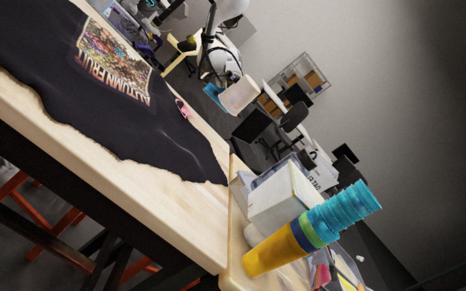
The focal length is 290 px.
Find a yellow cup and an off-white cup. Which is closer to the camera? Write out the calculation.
Yellow cup: pixel (278, 255), depth ≈ 67.0 cm
Off-white cup: pixel (232, 97), depth ≈ 96.0 cm
Comparison: 67.0 < 96.0
Closer to the camera: yellow cup
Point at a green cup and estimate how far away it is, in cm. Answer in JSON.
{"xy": [308, 227], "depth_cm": 64.2}
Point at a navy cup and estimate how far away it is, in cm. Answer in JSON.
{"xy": [295, 222], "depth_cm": 66.9}
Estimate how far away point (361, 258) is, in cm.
100.1
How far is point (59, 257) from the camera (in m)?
1.050
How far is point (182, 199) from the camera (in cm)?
68.5
